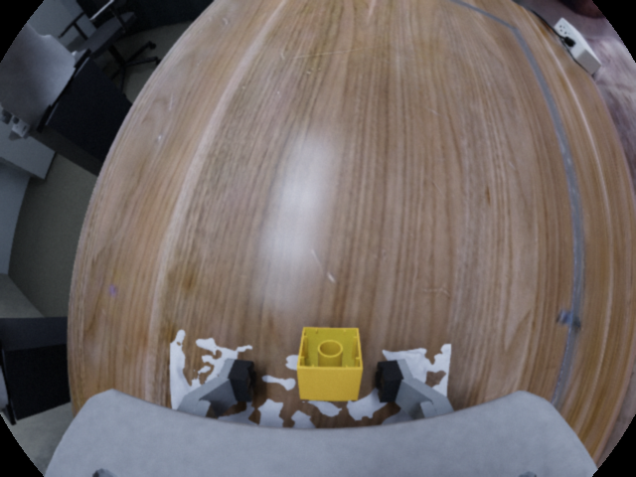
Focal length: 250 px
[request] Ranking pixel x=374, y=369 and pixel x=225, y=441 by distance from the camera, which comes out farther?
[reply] pixel x=374, y=369
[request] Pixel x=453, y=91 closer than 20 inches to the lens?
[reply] yes
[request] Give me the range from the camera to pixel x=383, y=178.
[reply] 6.3 inches
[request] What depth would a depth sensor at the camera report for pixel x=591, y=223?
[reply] 6.1 inches
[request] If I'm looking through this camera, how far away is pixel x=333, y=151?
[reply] 6.5 inches
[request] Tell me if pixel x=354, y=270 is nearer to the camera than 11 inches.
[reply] yes
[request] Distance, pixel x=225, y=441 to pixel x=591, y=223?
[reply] 14.1 inches
